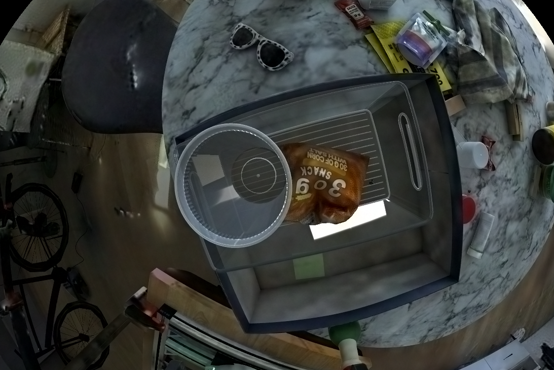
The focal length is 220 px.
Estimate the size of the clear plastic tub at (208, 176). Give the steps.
Physical size ≈ 11.7 cm
Edges: (233, 123), (233, 247)
Size in pixels = 247 − 123 = 124 px
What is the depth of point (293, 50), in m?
0.286
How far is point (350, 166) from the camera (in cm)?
25.9
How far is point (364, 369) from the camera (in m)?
0.081
